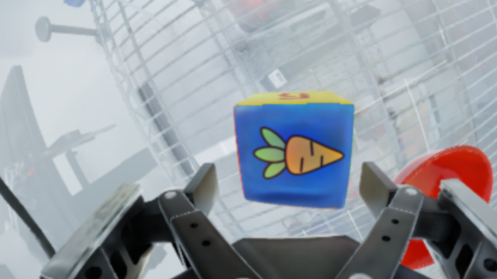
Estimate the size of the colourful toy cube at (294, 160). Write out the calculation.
Actual size ≈ 8.6 cm
Endpoints: (294, 92), (294, 207)
Size in the image = 207 − 92 = 115 px
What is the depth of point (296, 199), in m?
0.156
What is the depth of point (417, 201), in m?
0.074
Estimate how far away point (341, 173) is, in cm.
14.7
